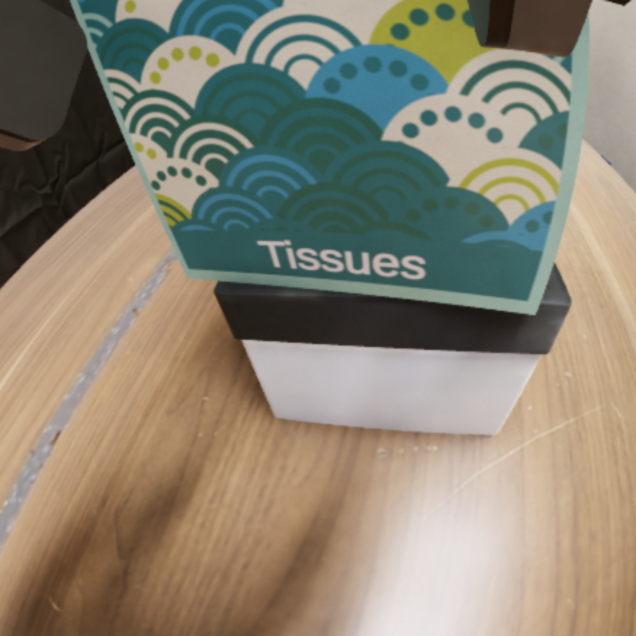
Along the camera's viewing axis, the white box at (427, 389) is 13 centimeters out.
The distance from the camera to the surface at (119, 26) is 6 centimeters.
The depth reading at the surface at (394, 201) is 8 centimeters.
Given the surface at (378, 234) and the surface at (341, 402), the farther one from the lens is the surface at (341, 402).
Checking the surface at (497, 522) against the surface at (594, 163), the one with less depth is the surface at (497, 522).
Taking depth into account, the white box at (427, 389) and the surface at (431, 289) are 5 centimeters apart.
